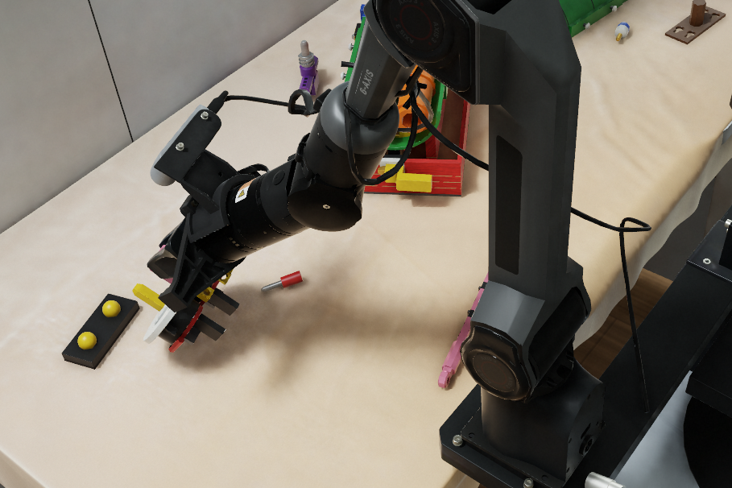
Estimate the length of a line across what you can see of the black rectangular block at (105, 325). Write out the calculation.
Physical size: about 8.5 cm
Endpoints: (76, 363), (127, 298)
Apparent size = sqrt((127 - 76)^2 + (363 - 298)^2) = 83 px
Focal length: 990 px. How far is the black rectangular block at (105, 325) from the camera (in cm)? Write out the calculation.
Depth = focal length * physical size / apparent size = 990 * 8.5 / 83 = 101.4 cm
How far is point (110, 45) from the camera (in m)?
1.169
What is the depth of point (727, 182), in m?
1.639
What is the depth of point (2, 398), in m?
0.957
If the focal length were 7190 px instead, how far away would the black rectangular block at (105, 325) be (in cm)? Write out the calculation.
Depth = focal length * physical size / apparent size = 7190 * 8.5 / 83 = 736.3 cm
